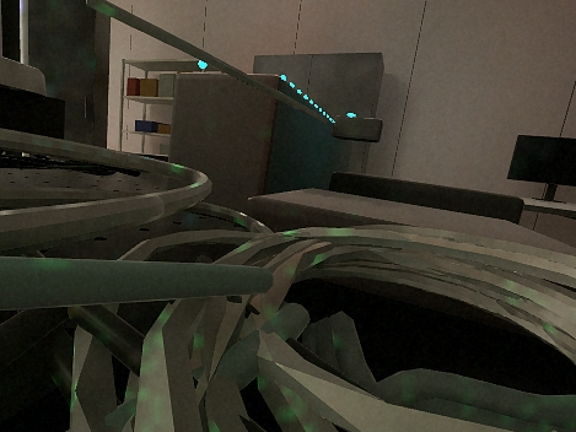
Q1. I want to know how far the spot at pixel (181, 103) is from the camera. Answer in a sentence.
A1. The distance from the camera to the spot at pixel (181, 103) is 238mm.

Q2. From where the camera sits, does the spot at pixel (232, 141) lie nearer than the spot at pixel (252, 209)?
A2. no

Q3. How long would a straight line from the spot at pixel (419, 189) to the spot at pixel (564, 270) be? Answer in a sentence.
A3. Taking depth into account, the spot at pixel (419, 189) and the spot at pixel (564, 270) are 208mm apart.

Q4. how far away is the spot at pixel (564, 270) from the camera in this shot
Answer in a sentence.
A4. The distance from the camera to the spot at pixel (564, 270) comes out to 85mm.

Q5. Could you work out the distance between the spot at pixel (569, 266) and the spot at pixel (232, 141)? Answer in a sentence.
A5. Going straight from the spot at pixel (569, 266) to the spot at pixel (232, 141) covers 193mm.

